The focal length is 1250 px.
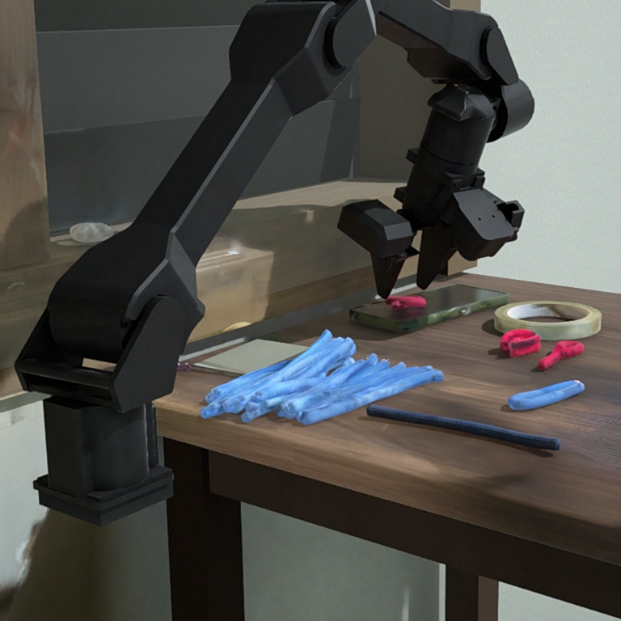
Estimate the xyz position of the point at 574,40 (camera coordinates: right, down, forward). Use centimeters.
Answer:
(33.3, -34.1, 157.5)

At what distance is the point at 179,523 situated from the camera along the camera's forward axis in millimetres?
1057

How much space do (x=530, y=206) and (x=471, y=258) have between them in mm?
441

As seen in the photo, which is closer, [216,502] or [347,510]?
[347,510]

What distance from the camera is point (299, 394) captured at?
3.146ft

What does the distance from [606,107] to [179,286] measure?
3.433ft

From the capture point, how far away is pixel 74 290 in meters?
0.767

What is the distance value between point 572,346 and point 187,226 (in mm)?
430

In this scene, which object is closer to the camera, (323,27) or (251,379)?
(323,27)

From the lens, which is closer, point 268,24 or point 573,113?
point 268,24

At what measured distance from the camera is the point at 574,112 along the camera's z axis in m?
1.601

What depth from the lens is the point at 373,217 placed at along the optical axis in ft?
3.669

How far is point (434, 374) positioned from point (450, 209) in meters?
0.186

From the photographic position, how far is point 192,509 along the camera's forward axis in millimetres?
1044

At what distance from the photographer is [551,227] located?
5.234ft

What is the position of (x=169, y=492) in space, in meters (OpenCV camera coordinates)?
(-0.090, 0.116, 0.794)

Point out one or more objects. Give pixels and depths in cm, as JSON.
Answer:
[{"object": "black phone", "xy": [381, 313], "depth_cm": 120.9}, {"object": "dark blue cord", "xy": [370, 411], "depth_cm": 93.0}]

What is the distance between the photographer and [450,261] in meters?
1.384
